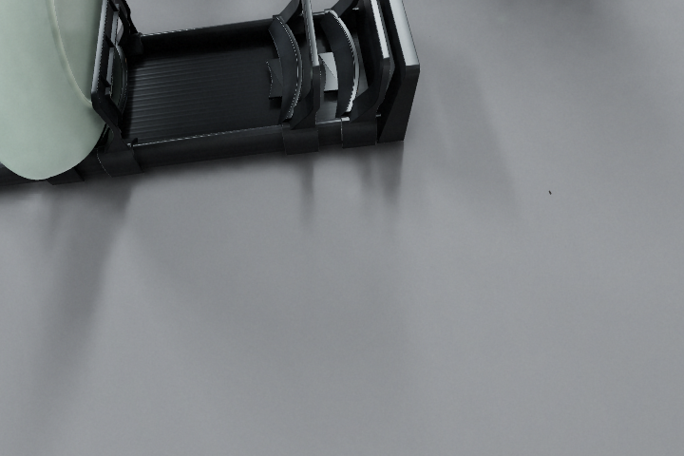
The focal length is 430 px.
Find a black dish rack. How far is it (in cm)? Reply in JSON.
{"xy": [189, 83], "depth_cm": 32.7}
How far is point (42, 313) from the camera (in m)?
0.264
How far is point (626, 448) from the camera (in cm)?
21.3
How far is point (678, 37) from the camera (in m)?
0.320
